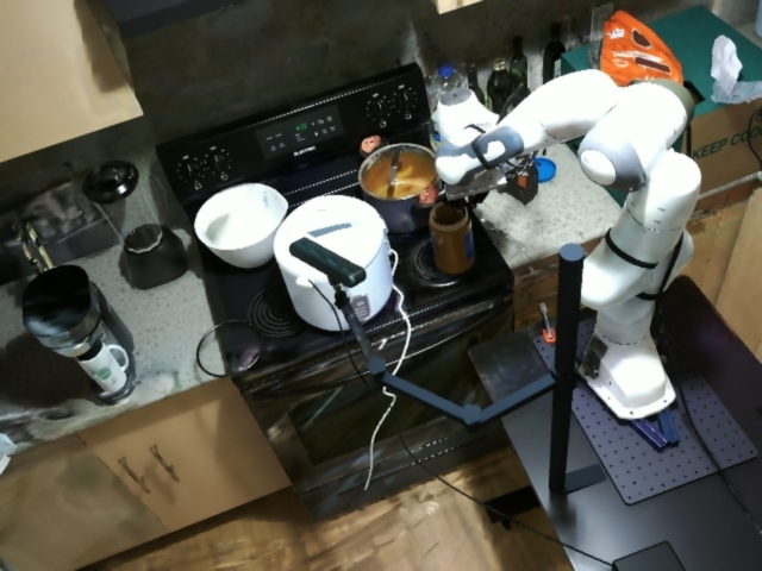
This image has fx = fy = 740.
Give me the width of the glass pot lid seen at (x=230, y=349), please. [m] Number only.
0.17
